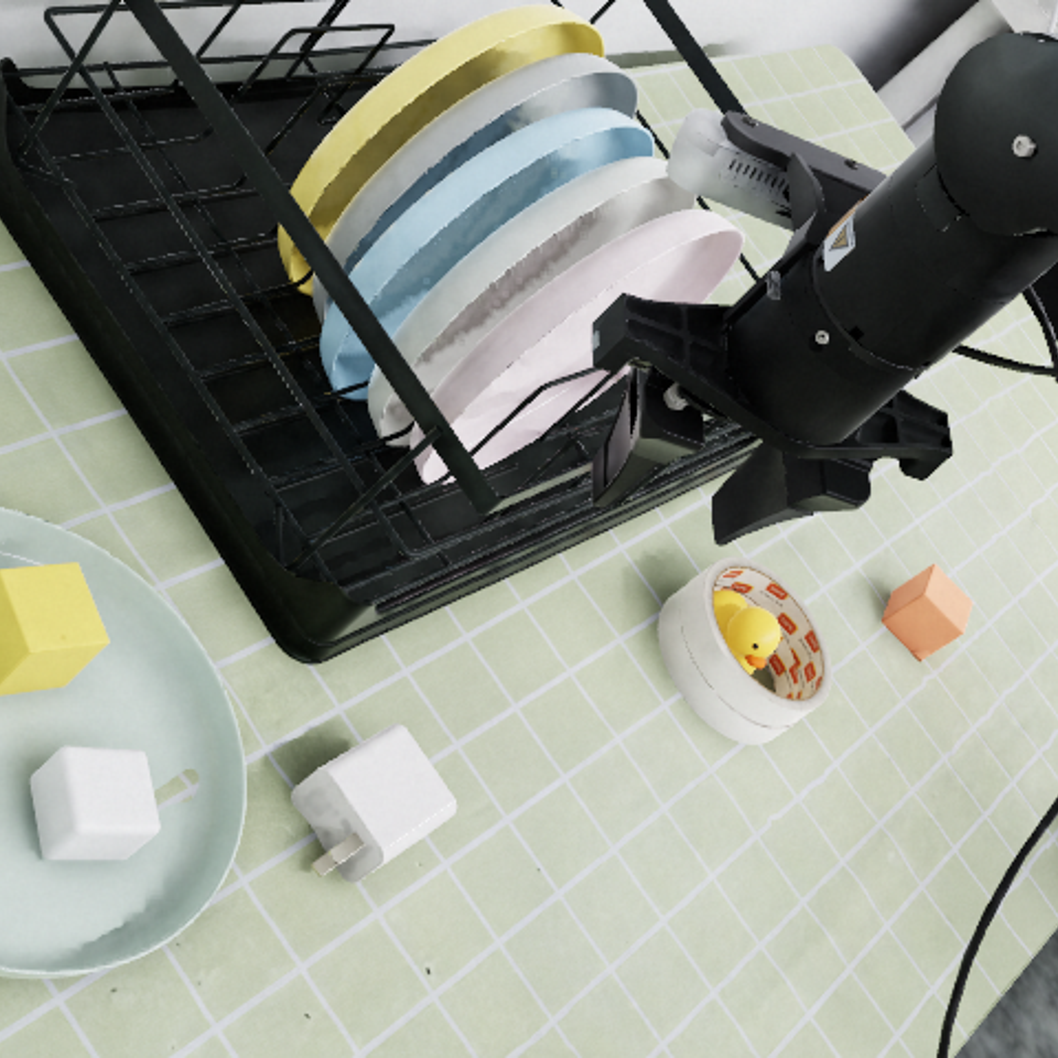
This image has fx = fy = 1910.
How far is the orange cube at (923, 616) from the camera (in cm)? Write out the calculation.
Actual size ≈ 4.7 cm
Edge pixels: (899, 639), (956, 586)
Apparent size = √((956 − 899)² + (639 − 586)²) = 78 px
Distance = focal length × actual size / apparent size = 1910 × 4.7 / 78 = 115.1 cm
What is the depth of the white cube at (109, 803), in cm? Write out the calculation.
Actual size ≈ 4.3 cm
Edge pixels: (33, 803), (156, 803)
Apparent size = 156 − 33 = 123 px
Distance = focal length × actual size / apparent size = 1910 × 4.3 / 123 = 66.8 cm
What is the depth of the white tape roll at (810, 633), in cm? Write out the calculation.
Actual size ≈ 8.9 cm
Edge pixels: (706, 568), (804, 714)
Apparent size = √((804 − 706)² + (714 − 568)²) = 176 px
Distance = focal length × actual size / apparent size = 1910 × 8.9 / 176 = 96.6 cm
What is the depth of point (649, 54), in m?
1.475
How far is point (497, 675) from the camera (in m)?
0.884
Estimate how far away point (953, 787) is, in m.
1.085
